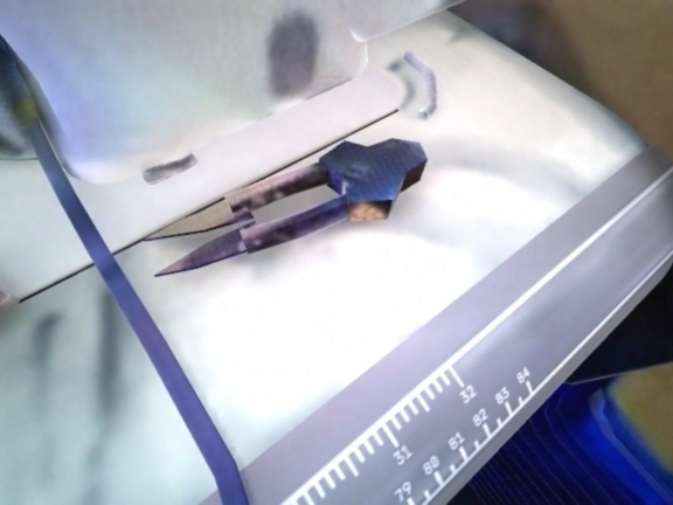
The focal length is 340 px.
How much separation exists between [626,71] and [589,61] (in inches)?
0.73

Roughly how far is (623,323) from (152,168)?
244mm

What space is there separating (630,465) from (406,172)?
13.64 inches

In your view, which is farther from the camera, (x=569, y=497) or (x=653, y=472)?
(x=569, y=497)

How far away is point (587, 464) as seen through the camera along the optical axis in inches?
12.99

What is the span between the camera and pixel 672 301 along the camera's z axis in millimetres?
166

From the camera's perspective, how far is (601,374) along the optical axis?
0.21 m

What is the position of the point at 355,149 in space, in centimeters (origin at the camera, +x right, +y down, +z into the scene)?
(0.6, -3.6, 12.1)

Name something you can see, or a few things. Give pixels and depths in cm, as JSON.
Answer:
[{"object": "dark thread snips", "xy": [361, 192], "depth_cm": 11.1}]

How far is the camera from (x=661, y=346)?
17.1cm

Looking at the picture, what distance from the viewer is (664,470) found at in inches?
11.09

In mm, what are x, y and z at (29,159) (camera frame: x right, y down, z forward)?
(-113, -34, 123)

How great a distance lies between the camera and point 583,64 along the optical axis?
19.2cm

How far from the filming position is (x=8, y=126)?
12.9 centimetres

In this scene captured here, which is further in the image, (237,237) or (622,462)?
(622,462)

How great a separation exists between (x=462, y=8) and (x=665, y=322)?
0.21 meters

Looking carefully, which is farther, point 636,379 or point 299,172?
point 636,379

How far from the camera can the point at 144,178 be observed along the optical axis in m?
0.12
